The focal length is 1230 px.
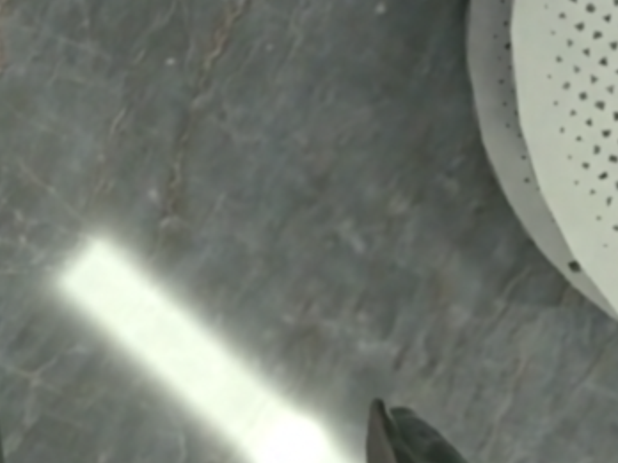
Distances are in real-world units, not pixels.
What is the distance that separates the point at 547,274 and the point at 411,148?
55 millimetres

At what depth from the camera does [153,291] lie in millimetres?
364

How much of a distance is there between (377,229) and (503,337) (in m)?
0.049

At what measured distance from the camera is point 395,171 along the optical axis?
36.2 cm

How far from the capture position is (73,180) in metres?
0.359

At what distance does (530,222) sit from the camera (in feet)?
1.190

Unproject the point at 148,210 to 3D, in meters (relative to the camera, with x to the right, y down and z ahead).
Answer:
(-0.047, -0.006, 0.361)

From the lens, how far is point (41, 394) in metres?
0.367

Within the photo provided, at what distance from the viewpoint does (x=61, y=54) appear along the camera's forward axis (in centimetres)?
35.3

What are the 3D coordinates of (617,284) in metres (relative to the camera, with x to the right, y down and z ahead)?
(0.073, 0.012, 0.302)

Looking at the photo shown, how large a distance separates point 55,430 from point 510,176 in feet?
0.506

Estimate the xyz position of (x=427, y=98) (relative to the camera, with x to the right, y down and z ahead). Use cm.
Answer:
(3.4, -3.9, 35.9)

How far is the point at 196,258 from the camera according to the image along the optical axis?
36.3 cm

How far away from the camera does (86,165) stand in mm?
358

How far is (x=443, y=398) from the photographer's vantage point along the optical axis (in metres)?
0.372
